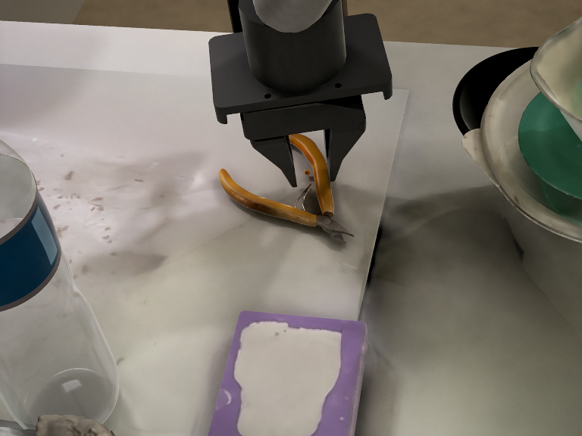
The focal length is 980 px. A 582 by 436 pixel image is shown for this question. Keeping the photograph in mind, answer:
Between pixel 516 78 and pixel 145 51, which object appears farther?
pixel 145 51

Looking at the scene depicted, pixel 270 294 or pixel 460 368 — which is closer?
pixel 460 368

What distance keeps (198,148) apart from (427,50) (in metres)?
0.189

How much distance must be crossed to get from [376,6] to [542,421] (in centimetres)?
155.7

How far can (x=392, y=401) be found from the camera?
54.0cm

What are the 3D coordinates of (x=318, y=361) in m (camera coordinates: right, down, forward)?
(0.015, 0.079, 0.537)

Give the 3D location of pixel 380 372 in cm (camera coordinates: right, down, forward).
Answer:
(5.0, 8.7, 55.3)

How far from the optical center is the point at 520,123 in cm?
52.8

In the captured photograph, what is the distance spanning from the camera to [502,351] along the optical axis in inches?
21.79

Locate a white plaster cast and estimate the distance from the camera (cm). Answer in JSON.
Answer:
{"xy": [301, 382], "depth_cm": 52.9}

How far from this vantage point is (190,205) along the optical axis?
2.142 feet

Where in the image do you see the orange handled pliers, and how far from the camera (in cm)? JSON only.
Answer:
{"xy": [333, 226], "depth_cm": 61.8}

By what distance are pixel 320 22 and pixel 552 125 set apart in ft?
0.448

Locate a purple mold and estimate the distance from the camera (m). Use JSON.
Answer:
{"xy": [342, 400], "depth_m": 0.519}

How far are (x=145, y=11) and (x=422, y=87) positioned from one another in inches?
56.95

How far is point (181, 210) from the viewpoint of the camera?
0.651 meters

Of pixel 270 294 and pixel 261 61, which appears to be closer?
pixel 261 61

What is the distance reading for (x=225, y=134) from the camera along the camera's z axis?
0.695 metres

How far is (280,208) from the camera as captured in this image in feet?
2.069

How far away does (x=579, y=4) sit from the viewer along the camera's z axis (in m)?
1.918
